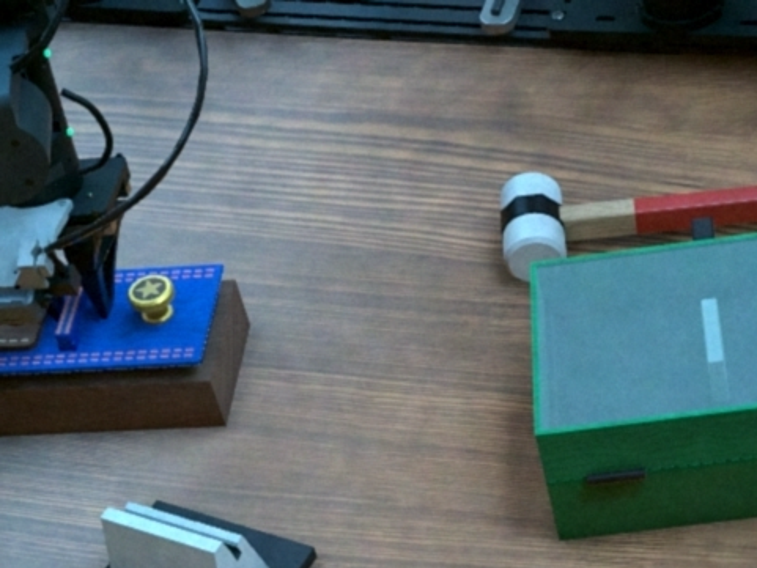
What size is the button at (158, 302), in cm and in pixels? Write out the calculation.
Physical size ≈ 3.2 cm
Edges: (138, 280), (171, 317)
Apparent size = √((171 − 138)² + (317 − 280)²) = 50 px
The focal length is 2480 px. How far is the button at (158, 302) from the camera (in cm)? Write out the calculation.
Distance = focal length × physical size ÷ apparent size = 2480 × 3.2 ÷ 50 = 158.7 cm
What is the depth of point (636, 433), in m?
1.45
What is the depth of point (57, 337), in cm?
161.9
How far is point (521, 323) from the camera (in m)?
1.66
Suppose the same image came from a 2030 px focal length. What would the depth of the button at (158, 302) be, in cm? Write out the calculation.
Distance = focal length × physical size ÷ apparent size = 2030 × 3.2 ÷ 50 = 129.9 cm
